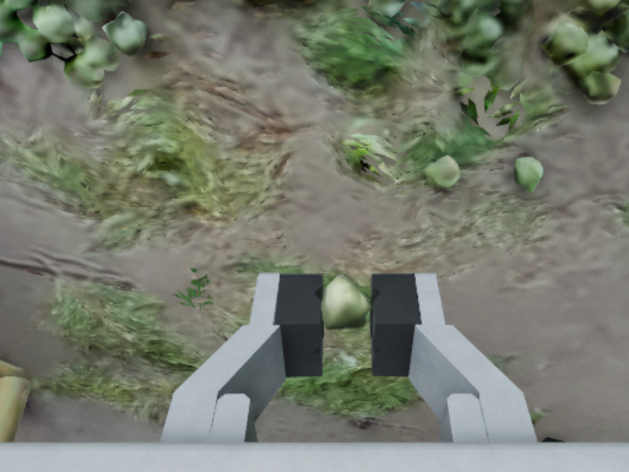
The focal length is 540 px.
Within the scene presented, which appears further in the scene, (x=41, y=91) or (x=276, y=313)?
(x=41, y=91)

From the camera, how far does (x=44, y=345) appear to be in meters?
0.301

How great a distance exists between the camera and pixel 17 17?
0.185 m

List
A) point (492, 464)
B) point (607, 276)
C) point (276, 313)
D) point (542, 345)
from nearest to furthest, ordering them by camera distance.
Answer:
point (492, 464), point (276, 313), point (607, 276), point (542, 345)

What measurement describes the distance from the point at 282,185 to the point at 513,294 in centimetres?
12.3

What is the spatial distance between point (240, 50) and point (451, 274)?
13.2 cm

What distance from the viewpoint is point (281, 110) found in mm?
201

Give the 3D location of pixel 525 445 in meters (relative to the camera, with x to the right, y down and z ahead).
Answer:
(0.032, 0.031, 0.080)

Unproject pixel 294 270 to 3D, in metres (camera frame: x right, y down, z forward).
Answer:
(-0.009, 0.016, 0.250)

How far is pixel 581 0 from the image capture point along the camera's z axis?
0.165 meters

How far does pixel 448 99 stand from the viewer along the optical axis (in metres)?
0.194

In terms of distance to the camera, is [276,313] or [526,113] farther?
[526,113]

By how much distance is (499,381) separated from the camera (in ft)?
0.316

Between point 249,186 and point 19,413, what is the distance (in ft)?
0.640

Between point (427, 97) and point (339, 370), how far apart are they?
16.9 cm

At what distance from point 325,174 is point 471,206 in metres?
0.063

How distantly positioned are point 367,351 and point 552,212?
11.7 cm

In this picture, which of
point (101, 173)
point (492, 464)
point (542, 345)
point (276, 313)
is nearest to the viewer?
point (492, 464)

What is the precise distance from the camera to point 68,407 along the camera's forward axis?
34.0 centimetres

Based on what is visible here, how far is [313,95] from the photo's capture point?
0.196m

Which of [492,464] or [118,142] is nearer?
[492,464]

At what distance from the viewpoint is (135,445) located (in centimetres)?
8.3

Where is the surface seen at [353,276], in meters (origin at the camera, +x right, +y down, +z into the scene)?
(0.018, 0.019, 0.251)
